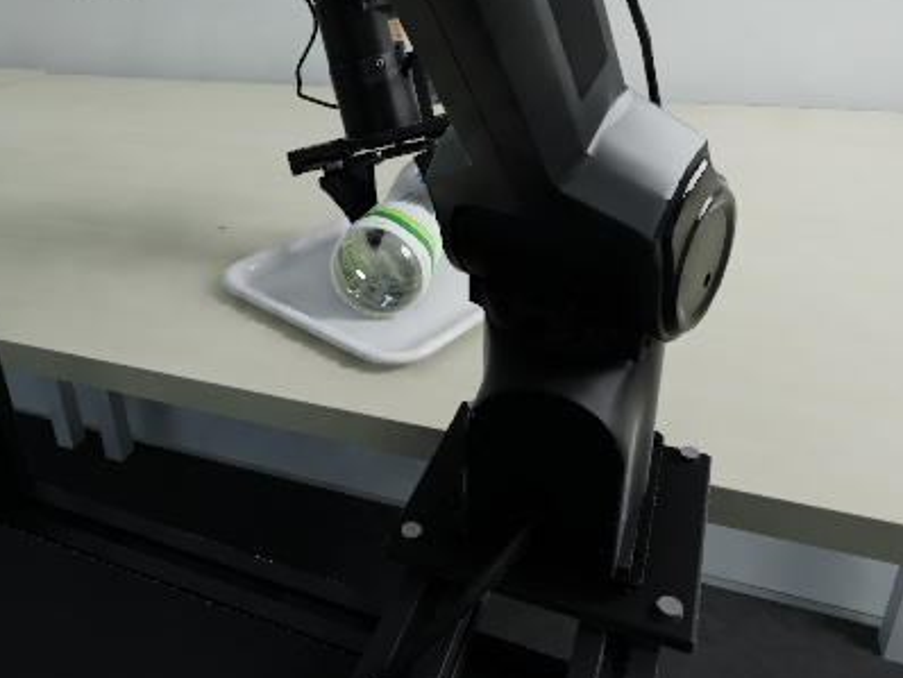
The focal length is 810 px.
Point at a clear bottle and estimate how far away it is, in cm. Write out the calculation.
Pixel: (382, 270)
Endpoints: (363, 216), (430, 276)
Apparent size = sqrt((430 - 363)^2 + (276 - 216)^2) = 90 px
Physical size ≈ 6.1 cm
Depth = focal length * physical size / apparent size = 810 * 6.1 / 90 = 54.9 cm
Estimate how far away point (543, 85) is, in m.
0.225
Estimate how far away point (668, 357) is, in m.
0.505
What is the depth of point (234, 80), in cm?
122.9
